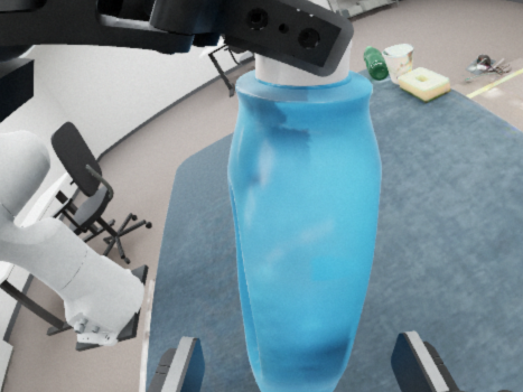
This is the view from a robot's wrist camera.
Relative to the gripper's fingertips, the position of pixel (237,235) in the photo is higher.
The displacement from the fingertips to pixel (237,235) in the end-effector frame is 2.9 centimeters to the left, 3.9 centimeters up and 3.2 centimeters forward.
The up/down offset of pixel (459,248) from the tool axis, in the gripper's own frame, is 4.8 centimeters down.
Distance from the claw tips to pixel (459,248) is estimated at 28.9 centimeters.
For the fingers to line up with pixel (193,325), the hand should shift 13.9 centimeters to the left.
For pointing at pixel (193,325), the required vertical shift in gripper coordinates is down.
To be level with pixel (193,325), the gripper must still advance 24.6 centimeters.
